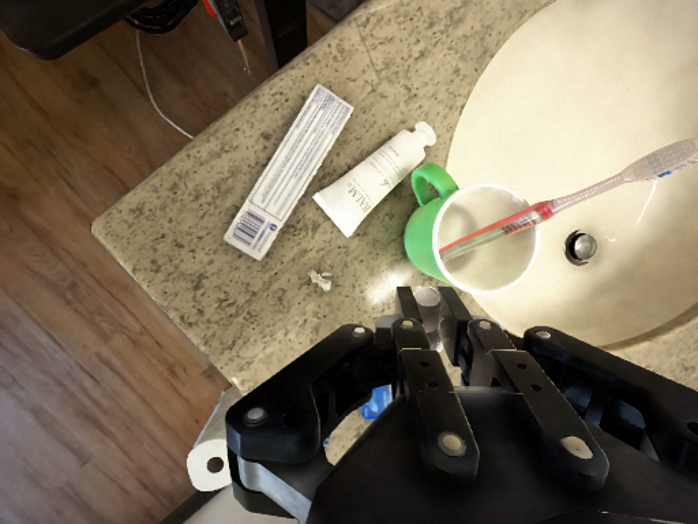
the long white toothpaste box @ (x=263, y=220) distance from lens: 26.5 centimetres
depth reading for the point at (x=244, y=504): 8.6 centimetres
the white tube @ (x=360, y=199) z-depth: 27.9 centimetres
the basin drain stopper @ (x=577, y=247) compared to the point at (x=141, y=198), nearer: the point at (x=141, y=198)
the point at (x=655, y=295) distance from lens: 43.0 centimetres
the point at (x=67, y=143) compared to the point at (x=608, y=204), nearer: the point at (x=608, y=204)
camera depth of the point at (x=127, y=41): 103.8 centimetres
